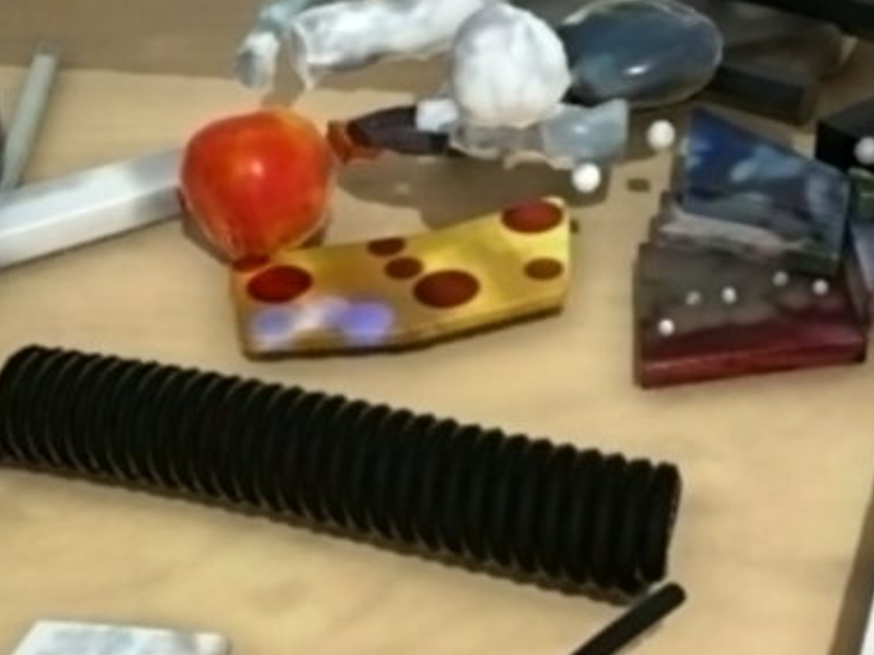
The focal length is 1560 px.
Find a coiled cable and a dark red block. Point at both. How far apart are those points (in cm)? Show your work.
Coiled cable: pixel (554, 524), depth ≈ 27.2 cm
Dark red block: pixel (736, 280), depth ≈ 33.8 cm
Gap in the image plane ≈ 7.0 cm
Depth gap = 33.8 - 27.2 = 6.6 cm
Distance = sqrt(gap in the image plane^2 + depth gap^2) = sqrt(7.0^2 + 6.6^2) = 9.6 cm
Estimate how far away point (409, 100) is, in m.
0.424
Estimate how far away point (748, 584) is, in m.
0.282
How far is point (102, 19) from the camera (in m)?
0.478
